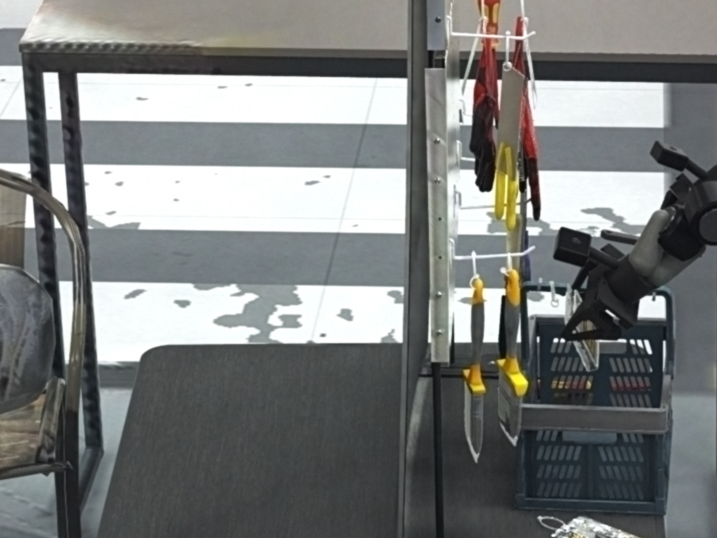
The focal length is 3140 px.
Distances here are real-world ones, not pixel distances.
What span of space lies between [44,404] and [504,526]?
4.290ft

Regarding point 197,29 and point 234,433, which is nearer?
point 234,433

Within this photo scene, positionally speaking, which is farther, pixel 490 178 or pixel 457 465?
pixel 457 465

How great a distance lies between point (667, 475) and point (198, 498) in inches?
24.26

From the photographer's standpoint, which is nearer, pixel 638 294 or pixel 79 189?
pixel 638 294

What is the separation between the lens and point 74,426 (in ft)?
16.381

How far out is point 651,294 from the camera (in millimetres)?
4084

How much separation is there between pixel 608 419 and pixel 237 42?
1.471 meters

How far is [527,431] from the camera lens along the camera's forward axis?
4.034 metres

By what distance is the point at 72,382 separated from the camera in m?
4.982

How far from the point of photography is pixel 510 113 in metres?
3.760

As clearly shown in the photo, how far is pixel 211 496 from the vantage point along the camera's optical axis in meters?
4.129

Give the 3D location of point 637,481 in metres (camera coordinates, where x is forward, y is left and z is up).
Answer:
(4.043, -0.359, -0.273)

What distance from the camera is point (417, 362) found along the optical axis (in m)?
4.437

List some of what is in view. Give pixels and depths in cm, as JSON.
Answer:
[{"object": "blue basket", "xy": [606, 476], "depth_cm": 404.5}, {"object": "yellow handled pliers", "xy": [587, 534], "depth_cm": 398.5}]

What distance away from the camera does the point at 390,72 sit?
205.72 inches

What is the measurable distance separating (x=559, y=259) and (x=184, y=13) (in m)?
1.648

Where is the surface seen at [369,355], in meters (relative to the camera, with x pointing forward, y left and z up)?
(4.541, -0.016, -0.125)
